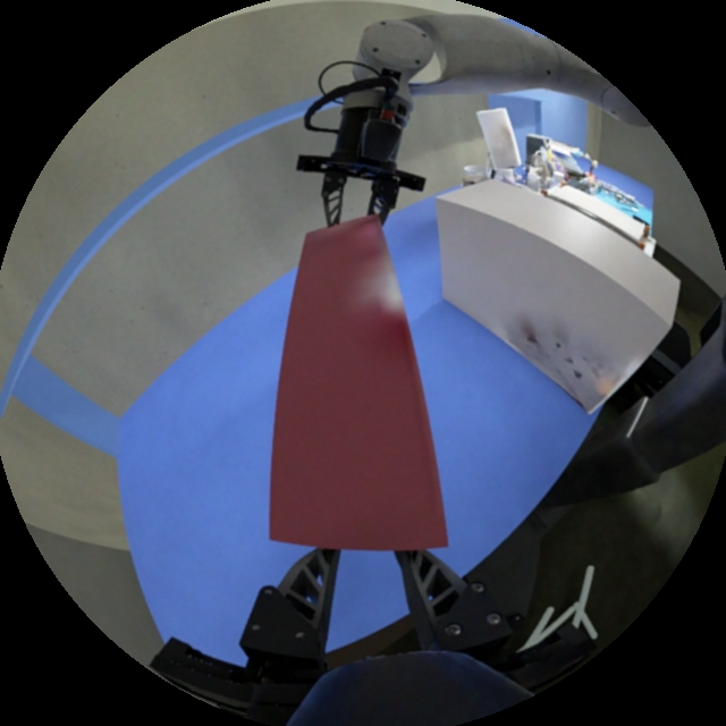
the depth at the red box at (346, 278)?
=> 0.202 m
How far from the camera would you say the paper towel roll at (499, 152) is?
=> 0.385 m
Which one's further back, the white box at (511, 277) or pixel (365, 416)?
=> The white box at (511, 277)
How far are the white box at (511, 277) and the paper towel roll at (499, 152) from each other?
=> 0.421 m
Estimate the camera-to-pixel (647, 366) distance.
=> 0.491 m
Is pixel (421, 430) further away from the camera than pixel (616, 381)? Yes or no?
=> No
